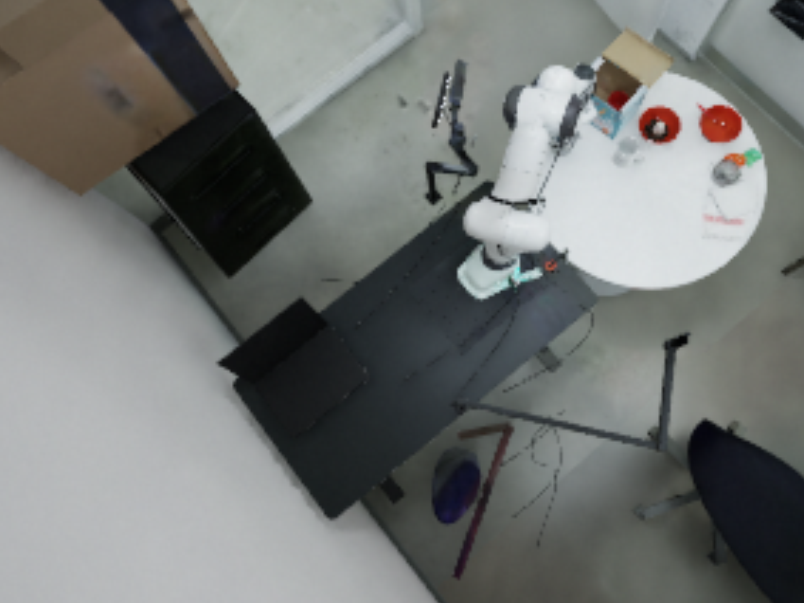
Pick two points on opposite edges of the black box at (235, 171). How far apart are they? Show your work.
Real size ≈ 53.2 cm
Endpoints: (175, 224), (273, 139)
Size in pixels = √((273 - 175)² + (224 - 139)²) = 130 px
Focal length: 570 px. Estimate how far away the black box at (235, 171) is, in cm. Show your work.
Distance = focal length × real size / size in pixels = 570 × 53.2 / 130 = 233.3 cm
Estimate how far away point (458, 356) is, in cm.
199.8
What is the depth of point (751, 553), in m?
2.165
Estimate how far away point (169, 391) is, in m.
1.639
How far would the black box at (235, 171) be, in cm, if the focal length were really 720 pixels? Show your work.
Distance = focal length × real size / size in pixels = 720 × 53.2 / 130 = 294.6 cm
